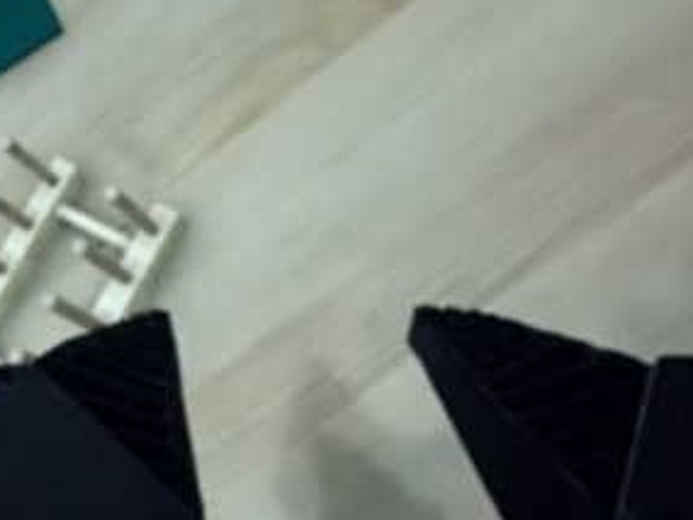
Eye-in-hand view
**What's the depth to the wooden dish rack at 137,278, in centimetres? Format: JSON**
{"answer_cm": 36}

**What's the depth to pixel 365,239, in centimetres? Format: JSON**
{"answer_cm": 37}

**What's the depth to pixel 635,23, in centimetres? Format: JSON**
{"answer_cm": 38}

